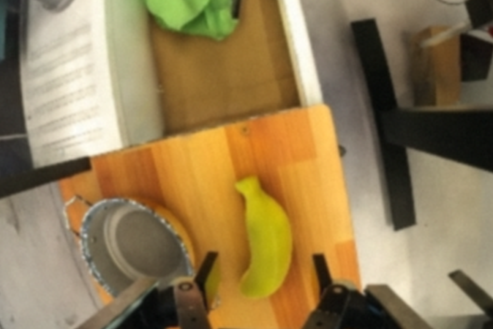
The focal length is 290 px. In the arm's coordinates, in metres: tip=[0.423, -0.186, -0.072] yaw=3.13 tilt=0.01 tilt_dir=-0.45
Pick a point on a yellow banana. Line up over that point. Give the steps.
Yellow banana: pixel (272, 252)
Spot straight below the gripper: (266, 260)
Error right in the picture: about 0.004 m
Error up in the picture: about 0.006 m
Picture right, in the arm's axes = (cos(yaw), sin(yaw)) = (cos(3.13), sin(3.13)) = (-1.000, 0.012)
Picture up, in the arm's axes = (-sin(yaw), cos(yaw)) = (-0.012, -1.000)
Move = error right * picture right + error up * picture up = 0.004 * (-1.000, 0.012) + 0.006 * (-0.012, -1.000) = (-0.004, -0.006) m
New position = tip + move = (0.423, -0.186) + (-0.004, -0.006) = (0.419, -0.192) m
Distance to move = sqrt((-0.004)^2 + (-0.006)^2) = 0.007 m
Lined up before moving (within 0.02 m)? 0.007 < 0.02, so yes
